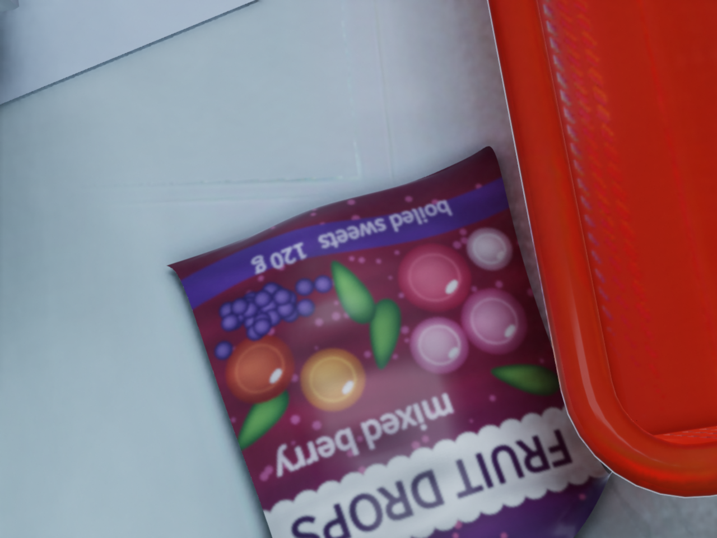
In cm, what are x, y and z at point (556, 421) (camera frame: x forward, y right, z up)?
(67.4, 7.5, -5.8)

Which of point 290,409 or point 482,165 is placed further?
point 482,165

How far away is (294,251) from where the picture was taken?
679 mm

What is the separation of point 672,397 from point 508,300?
0.075m

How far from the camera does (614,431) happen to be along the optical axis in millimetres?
578

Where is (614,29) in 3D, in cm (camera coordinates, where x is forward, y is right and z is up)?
(73.0, 10.5, 9.8)

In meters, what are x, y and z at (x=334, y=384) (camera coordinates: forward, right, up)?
(0.662, -0.009, -0.043)

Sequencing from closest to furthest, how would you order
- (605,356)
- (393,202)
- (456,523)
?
(605,356)
(456,523)
(393,202)

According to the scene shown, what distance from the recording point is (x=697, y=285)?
703 mm

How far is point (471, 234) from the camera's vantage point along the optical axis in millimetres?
688

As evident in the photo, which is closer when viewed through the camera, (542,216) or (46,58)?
(542,216)

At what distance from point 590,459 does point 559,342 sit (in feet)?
0.333

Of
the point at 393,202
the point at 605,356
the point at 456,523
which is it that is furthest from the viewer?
the point at 393,202

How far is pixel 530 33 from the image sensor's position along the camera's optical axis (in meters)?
0.614

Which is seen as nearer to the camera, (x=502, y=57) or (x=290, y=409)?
(x=502, y=57)

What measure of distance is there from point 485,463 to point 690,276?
119mm

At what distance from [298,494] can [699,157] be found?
214 millimetres

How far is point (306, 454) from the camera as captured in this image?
656 millimetres

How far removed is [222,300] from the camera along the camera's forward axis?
2.241ft

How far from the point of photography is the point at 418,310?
67.1cm

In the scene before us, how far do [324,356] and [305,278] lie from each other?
0.104 feet

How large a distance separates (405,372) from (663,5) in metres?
0.196

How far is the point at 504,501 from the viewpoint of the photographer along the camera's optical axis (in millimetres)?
653
